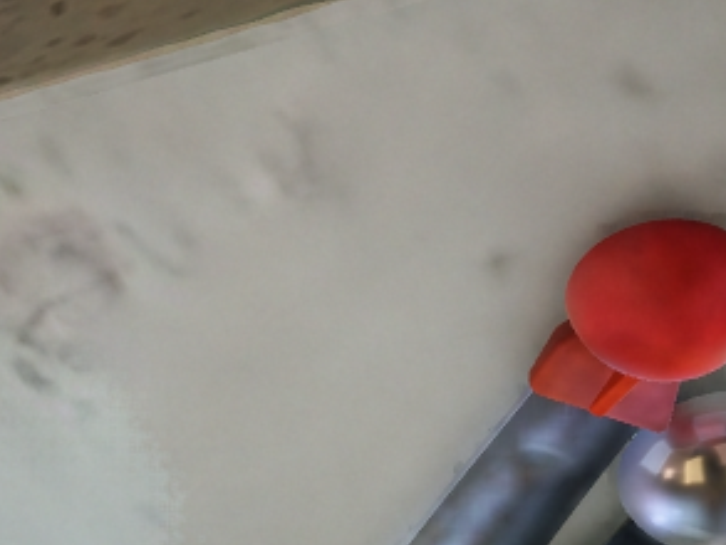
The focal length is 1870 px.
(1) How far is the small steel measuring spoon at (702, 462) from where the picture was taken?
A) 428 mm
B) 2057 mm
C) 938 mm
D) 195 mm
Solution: D)
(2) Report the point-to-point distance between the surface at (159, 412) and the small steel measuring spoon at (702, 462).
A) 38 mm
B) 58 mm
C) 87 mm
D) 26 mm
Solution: B)
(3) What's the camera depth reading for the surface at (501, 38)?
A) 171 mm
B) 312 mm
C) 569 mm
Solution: A)
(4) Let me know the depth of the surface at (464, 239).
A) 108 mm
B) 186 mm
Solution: B)
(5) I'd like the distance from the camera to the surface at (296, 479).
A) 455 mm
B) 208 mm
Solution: B)
